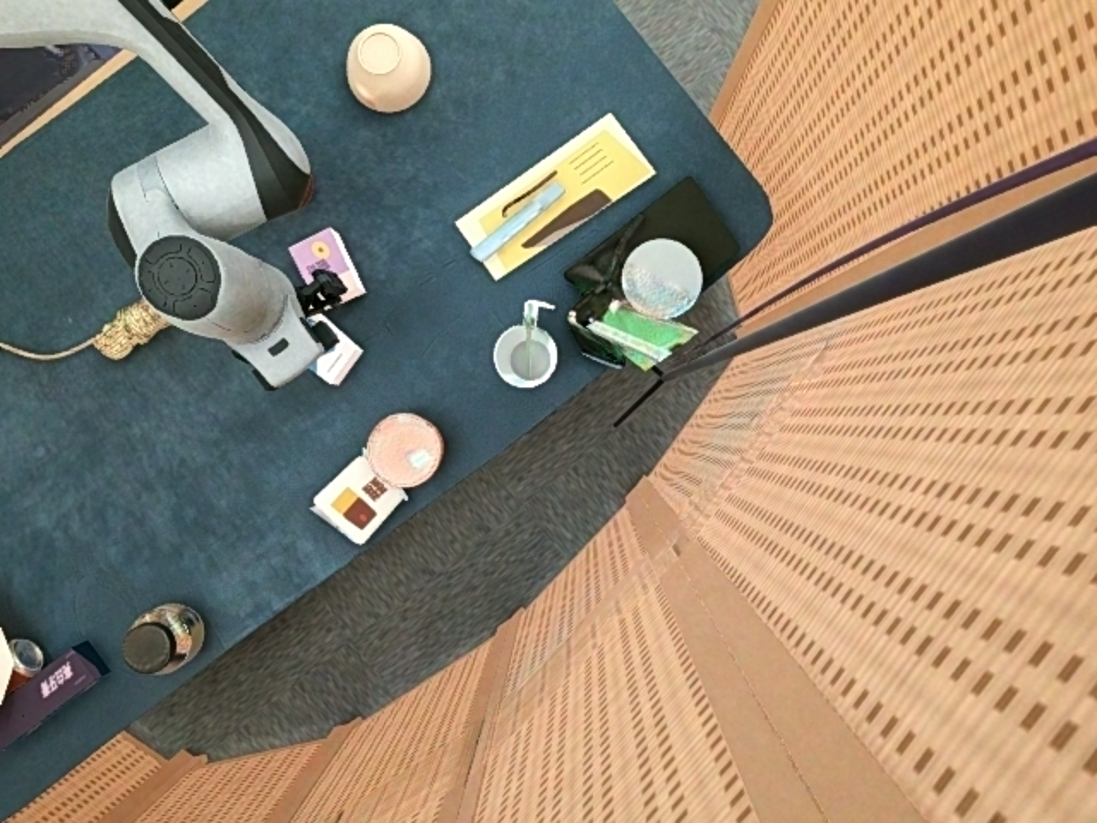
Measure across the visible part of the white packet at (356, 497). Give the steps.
Real span ≈ 8.6 cm
Edges: (335, 476), (382, 522)
Span in the image = √((382 − 335)² + (522 − 476)²) = 66 px
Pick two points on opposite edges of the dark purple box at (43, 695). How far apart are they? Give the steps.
Real span ≈ 5.5 cm
Edges: (30, 678), (56, 711)
Span in the image = √((56 − 30)² + (711 − 678)²) = 42 px
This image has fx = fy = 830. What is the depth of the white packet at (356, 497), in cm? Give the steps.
Depth = focal length × real span / span in the image = 830 × 8.6 / 66 = 108.2 cm
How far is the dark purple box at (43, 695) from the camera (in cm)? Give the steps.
Depth = focal length × real span / span in the image = 830 × 5.5 / 42 = 108.7 cm
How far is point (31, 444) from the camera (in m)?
1.134
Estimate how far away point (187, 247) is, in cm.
69.6
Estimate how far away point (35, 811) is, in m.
1.510
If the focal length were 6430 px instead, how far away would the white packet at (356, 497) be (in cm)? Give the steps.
Depth = focal length × real span / span in the image = 6430 × 8.6 / 66 = 837.8 cm
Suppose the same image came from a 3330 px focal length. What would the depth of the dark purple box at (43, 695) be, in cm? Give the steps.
Depth = focal length × real span / span in the image = 3330 × 5.5 / 42 = 436.1 cm
